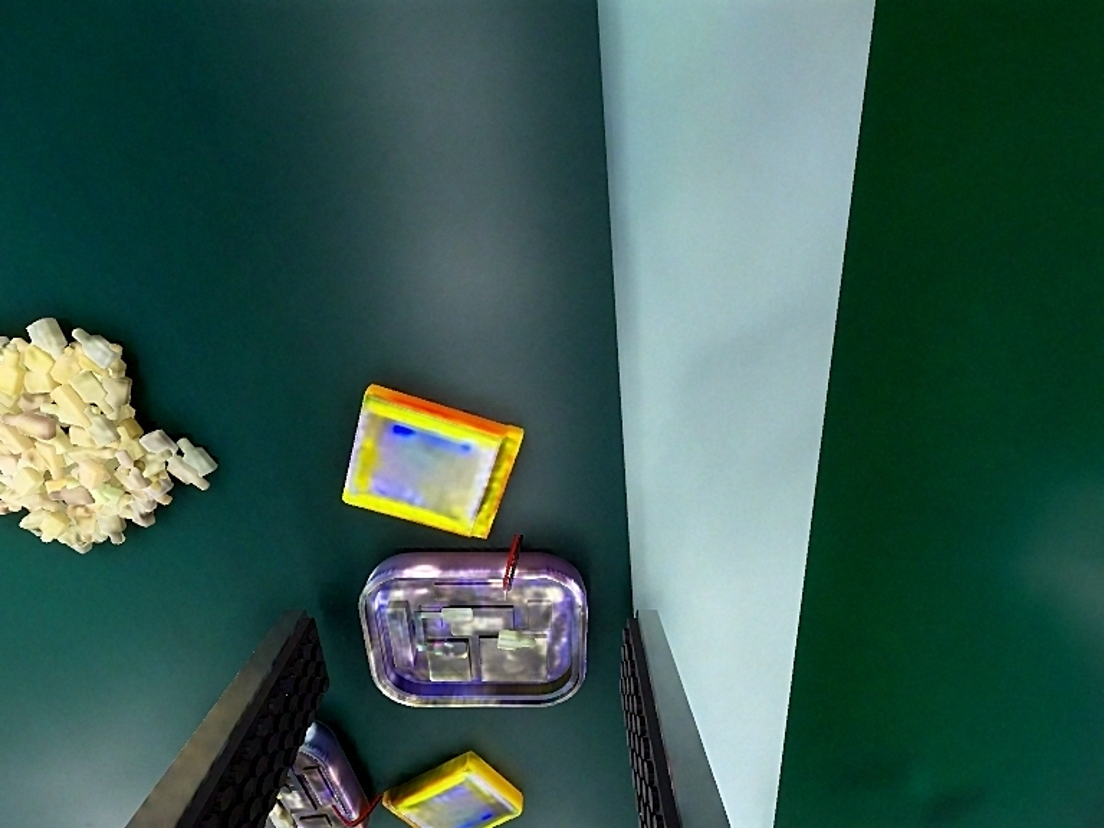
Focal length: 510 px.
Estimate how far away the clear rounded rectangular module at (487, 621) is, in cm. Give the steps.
True span: about 4.9 cm
Endpoints: (361, 621), (586, 621)
Apparent span = 586 - 361 = 225 px
Depth = focal length * true span / apparent span = 510 * 4.9 / 225 = 11.1 cm
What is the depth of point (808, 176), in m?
0.09
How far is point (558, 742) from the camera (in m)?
0.14
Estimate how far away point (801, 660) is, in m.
0.16
